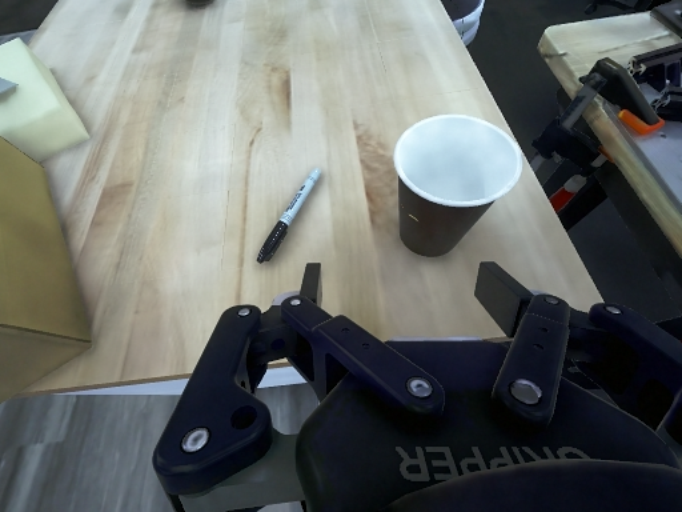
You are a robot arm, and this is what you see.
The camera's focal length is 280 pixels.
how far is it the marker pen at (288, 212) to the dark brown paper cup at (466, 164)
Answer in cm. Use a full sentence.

The segment joining the marker pen at (288, 212) and the dark brown paper cup at (466, 164) has a length of 18.4 centimetres.

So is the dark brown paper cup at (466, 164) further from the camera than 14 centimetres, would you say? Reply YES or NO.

YES

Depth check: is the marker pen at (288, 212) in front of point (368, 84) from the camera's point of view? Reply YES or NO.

YES

